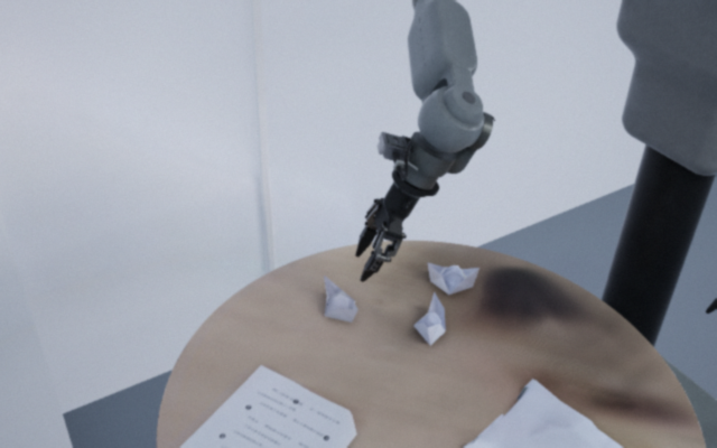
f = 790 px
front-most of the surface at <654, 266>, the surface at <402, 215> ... The surface at <402, 215>.
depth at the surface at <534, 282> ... 1.47 m.
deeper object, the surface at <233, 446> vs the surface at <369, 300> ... The surface at <369, 300>.
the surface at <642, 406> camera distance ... 1.24 m.
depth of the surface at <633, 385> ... 1.27 m.
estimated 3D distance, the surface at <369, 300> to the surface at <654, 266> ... 0.55 m.
